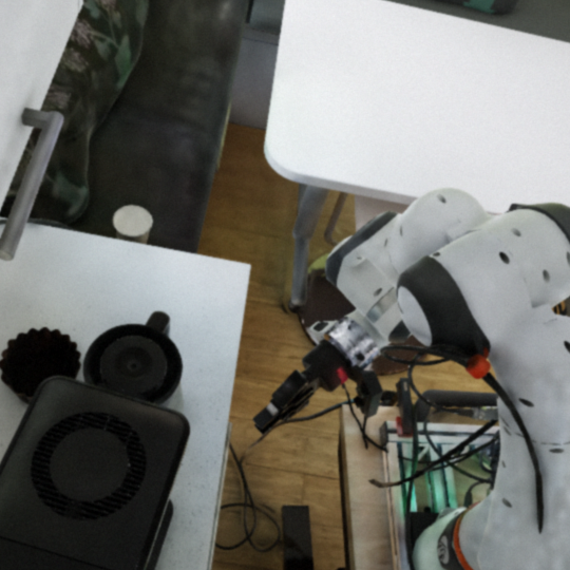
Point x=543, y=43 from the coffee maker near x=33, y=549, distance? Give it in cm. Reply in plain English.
About 204 cm apart.

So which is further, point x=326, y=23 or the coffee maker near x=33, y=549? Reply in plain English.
My answer is point x=326, y=23.

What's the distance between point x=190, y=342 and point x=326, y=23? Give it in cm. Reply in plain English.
Somewhere around 119 cm.

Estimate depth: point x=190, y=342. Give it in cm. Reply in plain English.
About 123 cm from the camera.

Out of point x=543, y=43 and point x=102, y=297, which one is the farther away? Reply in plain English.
Point x=543, y=43 is the more distant one.

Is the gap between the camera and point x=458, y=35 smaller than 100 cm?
No.

